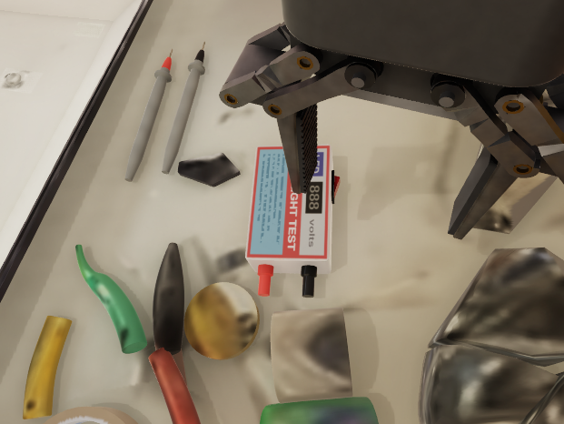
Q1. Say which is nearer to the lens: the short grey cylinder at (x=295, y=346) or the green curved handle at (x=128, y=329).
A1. short grey cylinder

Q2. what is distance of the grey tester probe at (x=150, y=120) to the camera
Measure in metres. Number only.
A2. 0.39

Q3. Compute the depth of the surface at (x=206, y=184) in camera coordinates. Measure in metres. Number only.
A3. 0.36

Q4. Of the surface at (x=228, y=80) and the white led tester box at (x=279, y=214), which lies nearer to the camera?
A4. surface at (x=228, y=80)

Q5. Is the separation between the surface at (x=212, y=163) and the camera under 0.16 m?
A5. Nope.

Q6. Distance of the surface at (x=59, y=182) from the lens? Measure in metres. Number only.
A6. 0.35

